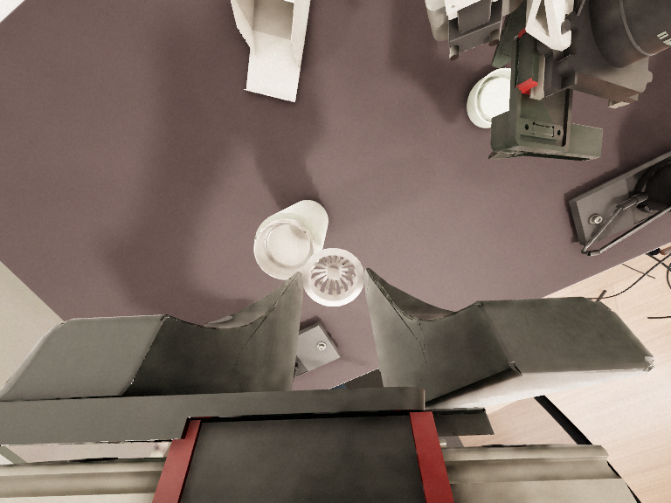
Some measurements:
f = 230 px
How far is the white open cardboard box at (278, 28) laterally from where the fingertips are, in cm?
left 5.9 cm
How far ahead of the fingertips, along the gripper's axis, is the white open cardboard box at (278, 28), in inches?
11.8 in
